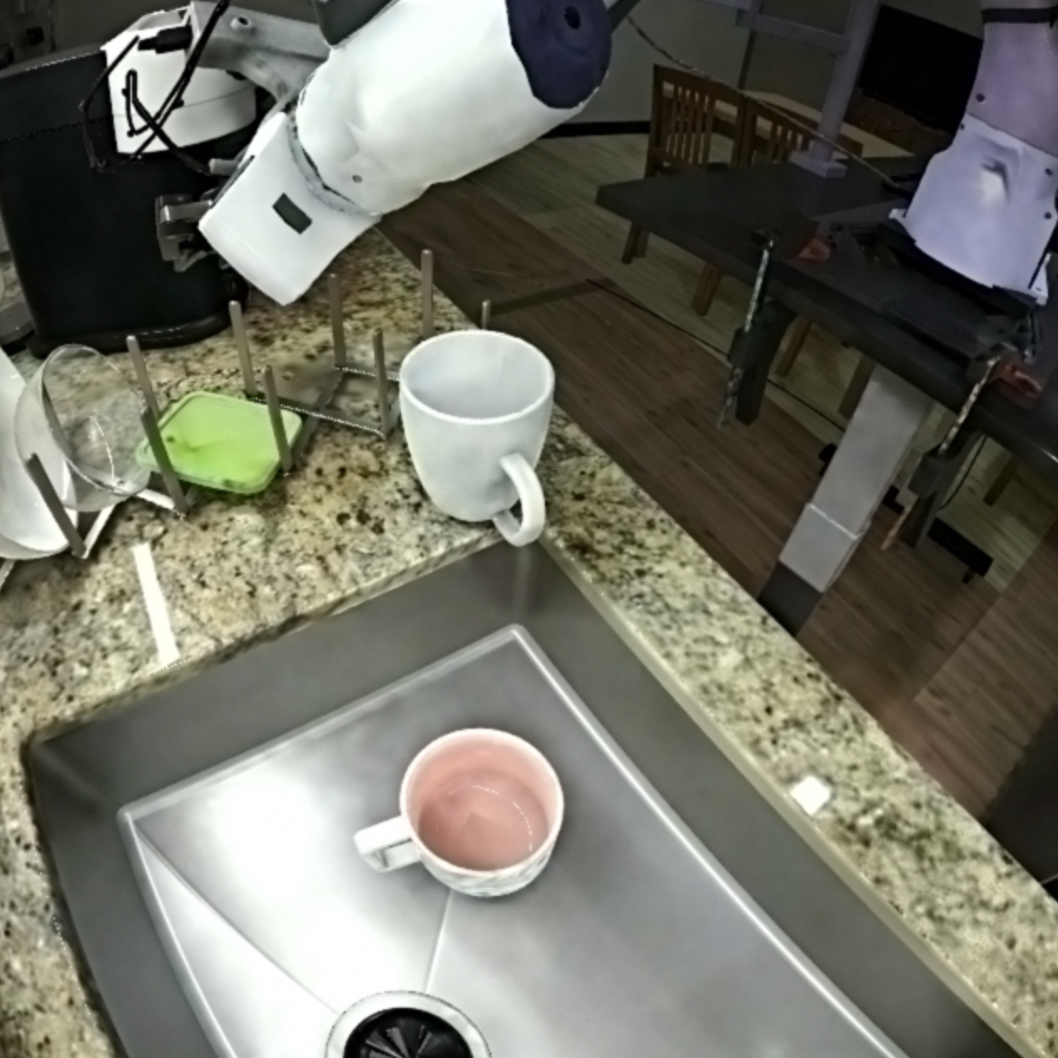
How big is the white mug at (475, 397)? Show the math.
Physical span ≈ 12.4 cm
Edge pixels: (466, 519), (480, 331)
Apparent span = √((480 - 466)² + (519 - 331)²) = 189 px
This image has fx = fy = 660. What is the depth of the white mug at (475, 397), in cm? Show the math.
Distance = focal length · physical span / apparent span = 660 · 12.4 / 189 = 43.3 cm
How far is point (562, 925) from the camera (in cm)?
39.5
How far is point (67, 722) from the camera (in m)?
0.289
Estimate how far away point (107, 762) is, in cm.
33.4
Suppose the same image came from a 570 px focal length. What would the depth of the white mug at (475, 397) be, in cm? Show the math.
Distance = focal length · physical span / apparent span = 570 · 12.4 / 189 = 37.4 cm
